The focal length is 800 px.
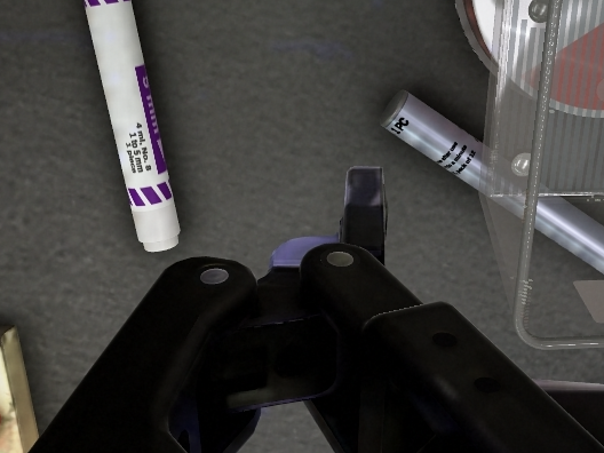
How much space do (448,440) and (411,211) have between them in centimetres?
21.1

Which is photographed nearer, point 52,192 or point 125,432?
point 125,432

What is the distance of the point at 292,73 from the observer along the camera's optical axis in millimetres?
275

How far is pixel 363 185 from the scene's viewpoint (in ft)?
0.499

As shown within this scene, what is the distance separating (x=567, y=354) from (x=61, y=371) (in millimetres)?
194

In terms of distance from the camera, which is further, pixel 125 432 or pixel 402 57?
pixel 402 57

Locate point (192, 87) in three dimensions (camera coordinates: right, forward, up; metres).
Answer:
(-0.037, 0.275, 0.048)

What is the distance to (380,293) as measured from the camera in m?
0.112

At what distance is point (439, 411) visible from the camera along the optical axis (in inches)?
3.37

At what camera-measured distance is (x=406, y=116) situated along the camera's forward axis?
266mm

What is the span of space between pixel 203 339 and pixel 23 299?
0.680 feet

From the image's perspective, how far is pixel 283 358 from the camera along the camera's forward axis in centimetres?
12.0

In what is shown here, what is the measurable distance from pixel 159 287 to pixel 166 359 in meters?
0.017

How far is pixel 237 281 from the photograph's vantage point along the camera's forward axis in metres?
0.117

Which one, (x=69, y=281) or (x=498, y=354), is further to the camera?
(x=69, y=281)

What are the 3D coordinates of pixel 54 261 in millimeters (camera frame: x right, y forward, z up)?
(-88, 290, -12)

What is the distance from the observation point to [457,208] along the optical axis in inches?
11.53
